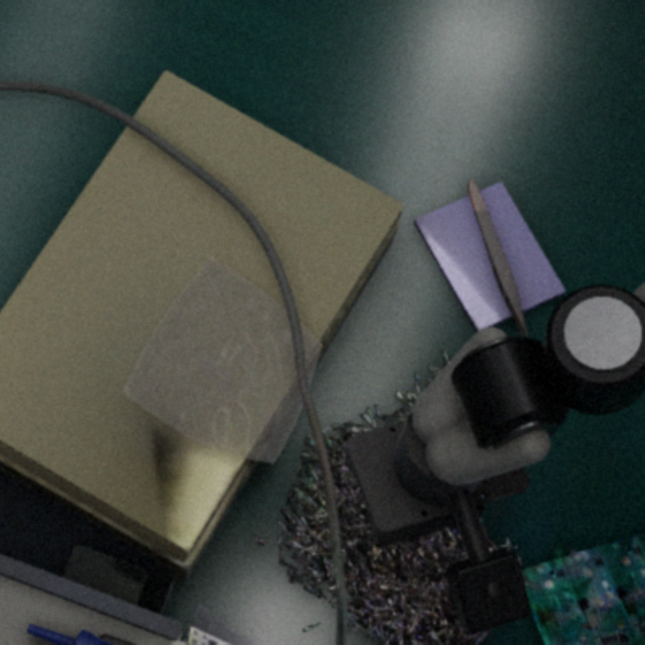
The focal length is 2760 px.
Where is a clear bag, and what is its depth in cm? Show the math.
Position in the image: (247, 395)
Edges: (160, 321), (299, 413)
Apparent size = √((299 − 160)² + (413 − 321)²) = 167 px
Physical size ≈ 11.0 cm
Depth = focal length × physical size ÷ apparent size = 2760 × 11.0 ÷ 167 = 181.8 cm
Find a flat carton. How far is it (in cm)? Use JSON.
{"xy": [166, 495], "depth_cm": 177.0}
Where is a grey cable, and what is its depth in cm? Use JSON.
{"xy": [337, 570], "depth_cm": 177.9}
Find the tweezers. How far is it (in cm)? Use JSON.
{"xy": [486, 221], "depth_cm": 191.5}
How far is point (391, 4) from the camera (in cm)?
198.6
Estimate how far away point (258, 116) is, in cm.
194.5
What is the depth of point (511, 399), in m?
1.61
